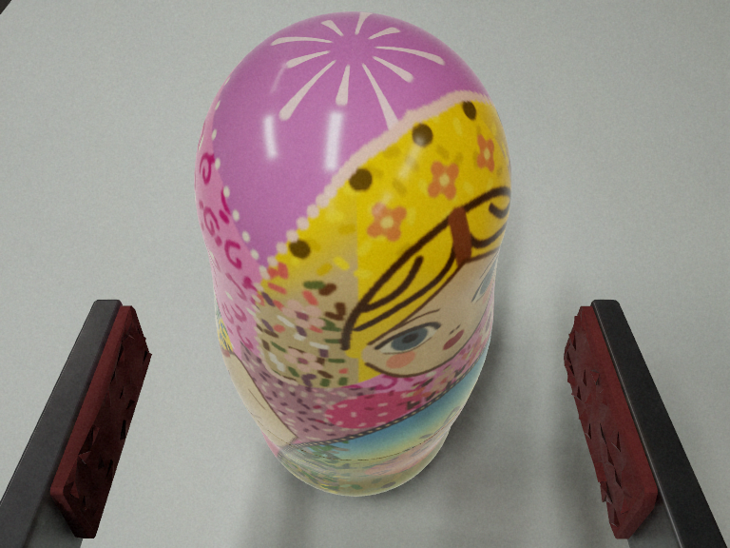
**With 50 millimetres more along my pointing direction, would I still be short of the spot at pixel (8, 405)?**
yes

**Along the approach axis only, how far from the fingertips to the spot at pixel (537, 329) (millimetres)?**
94 millimetres

**Please report the left/right offset of the spot at pixel (537, 329) from the gripper. In millimetres, please.**
76 millimetres right

